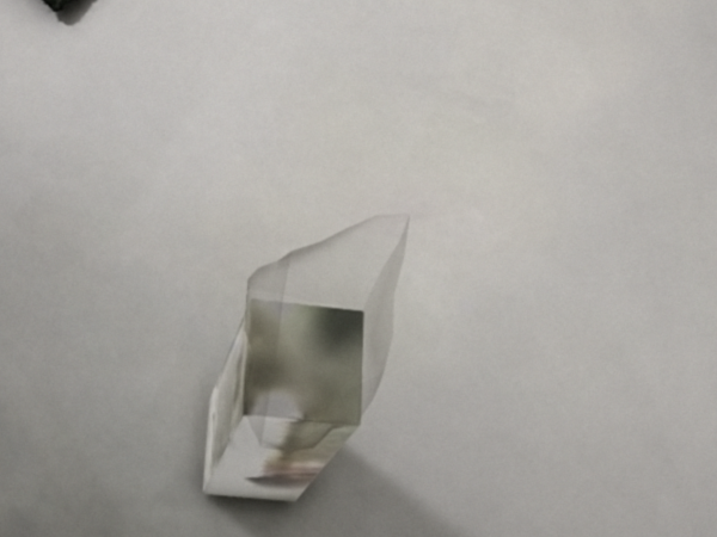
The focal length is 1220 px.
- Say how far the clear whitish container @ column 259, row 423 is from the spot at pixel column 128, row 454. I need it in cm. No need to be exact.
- 14 cm
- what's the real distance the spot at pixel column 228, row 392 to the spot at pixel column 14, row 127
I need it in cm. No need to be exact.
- 18 cm
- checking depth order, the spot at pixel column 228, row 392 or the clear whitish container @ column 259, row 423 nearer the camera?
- the clear whitish container @ column 259, row 423
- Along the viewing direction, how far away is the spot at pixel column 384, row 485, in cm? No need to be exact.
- 51 cm
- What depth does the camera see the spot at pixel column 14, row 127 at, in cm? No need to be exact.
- 53 cm
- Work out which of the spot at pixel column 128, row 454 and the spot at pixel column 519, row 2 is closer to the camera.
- the spot at pixel column 128, row 454
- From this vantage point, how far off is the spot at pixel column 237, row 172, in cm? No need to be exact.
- 55 cm
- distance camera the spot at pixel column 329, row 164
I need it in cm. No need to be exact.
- 56 cm
